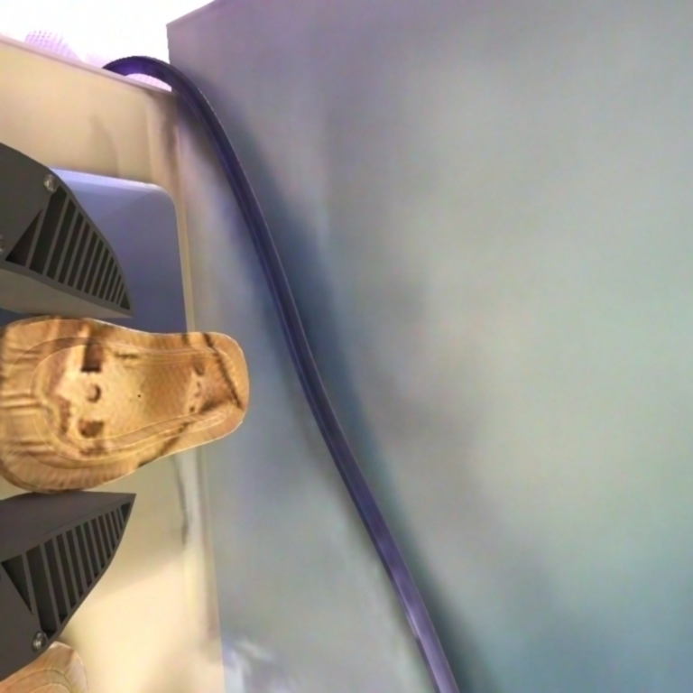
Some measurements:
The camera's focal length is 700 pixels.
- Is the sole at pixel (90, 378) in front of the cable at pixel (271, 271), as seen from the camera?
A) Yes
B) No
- A
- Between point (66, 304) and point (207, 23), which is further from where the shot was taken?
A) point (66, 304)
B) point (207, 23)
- B
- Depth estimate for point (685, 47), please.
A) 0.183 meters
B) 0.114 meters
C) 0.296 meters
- A
